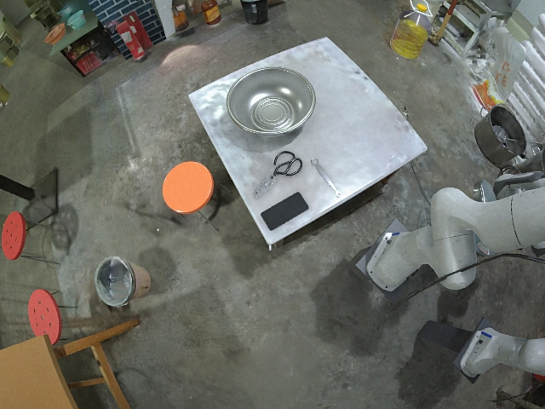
1. Estimate the distance from the camera to the orange stool at x=192, y=185.
113.0 cm
2. Say the depth of the spot at x=479, y=276.
123.2 cm
3. the large steel bowl at x=266, y=112 vs the steel stockpot at x=501, y=114, which is further away
the steel stockpot
